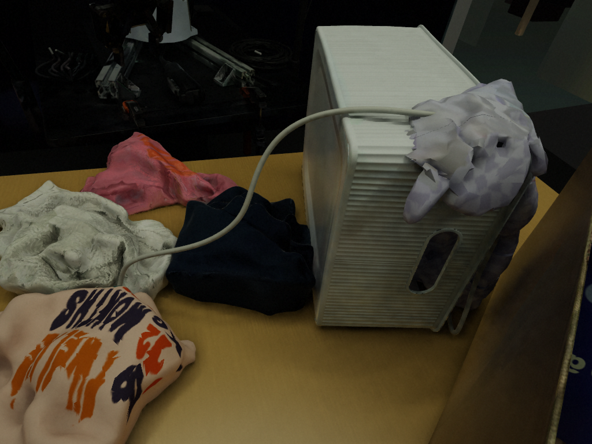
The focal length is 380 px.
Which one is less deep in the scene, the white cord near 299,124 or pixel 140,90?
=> The white cord near 299,124.
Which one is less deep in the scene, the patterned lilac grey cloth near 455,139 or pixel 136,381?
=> The patterned lilac grey cloth near 455,139.
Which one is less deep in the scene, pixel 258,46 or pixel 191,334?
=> Pixel 191,334.
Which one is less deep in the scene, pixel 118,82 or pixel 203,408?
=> Pixel 203,408.
